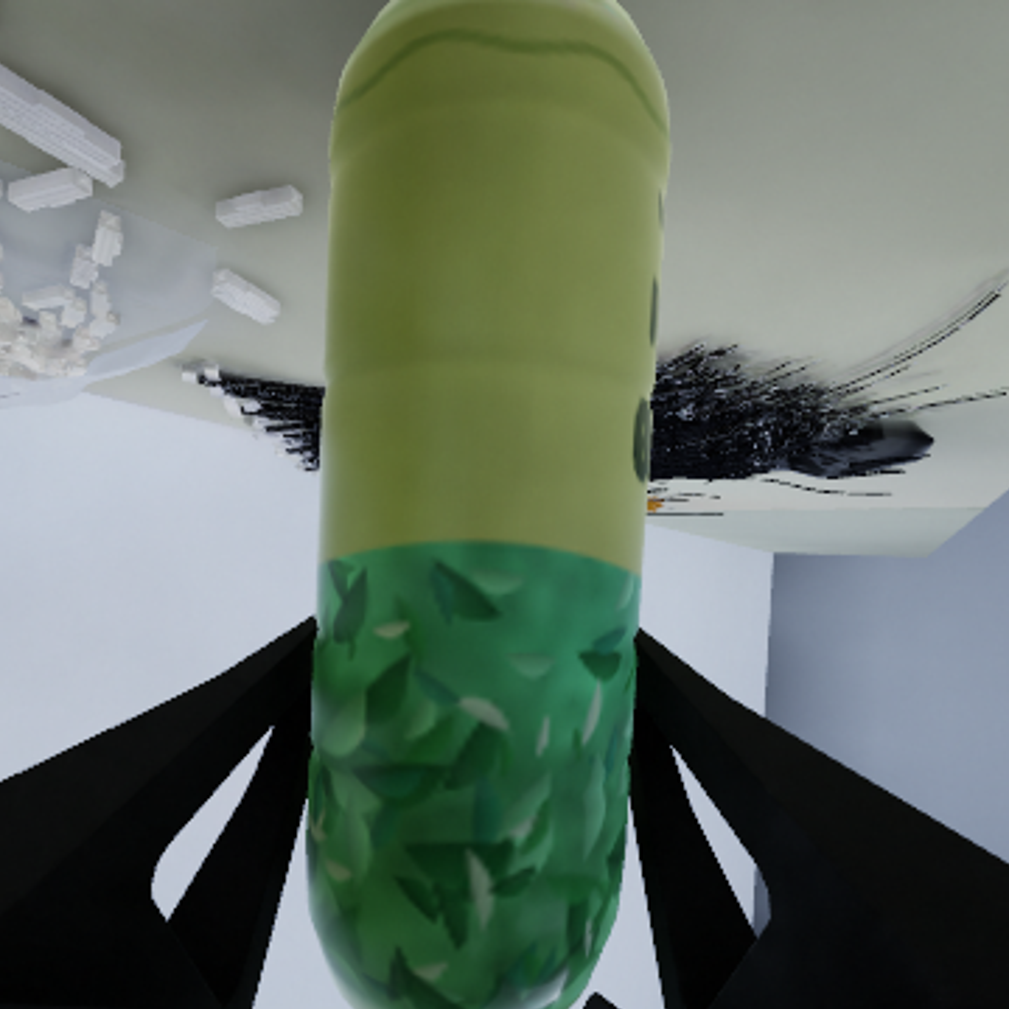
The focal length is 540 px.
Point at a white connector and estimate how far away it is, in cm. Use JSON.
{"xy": [234, 211], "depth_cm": 17.3}
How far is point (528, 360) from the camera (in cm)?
7.7
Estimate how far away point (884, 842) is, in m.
0.051
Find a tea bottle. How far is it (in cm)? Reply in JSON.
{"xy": [419, 853], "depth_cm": 8.0}
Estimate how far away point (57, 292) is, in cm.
23.9
